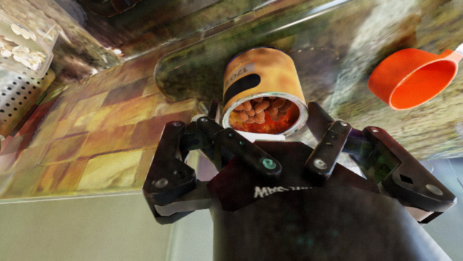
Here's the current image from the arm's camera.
- forward gap from the fingertips along the gripper's axis to the spot at pixel (143,37): 21.6 cm
- the spot at pixel (215,6) depth: 28.0 cm
- required lateral move for the spot at pixel (215,6): Left
- the spot at pixel (143,37) side relative to gripper (left/right): Left
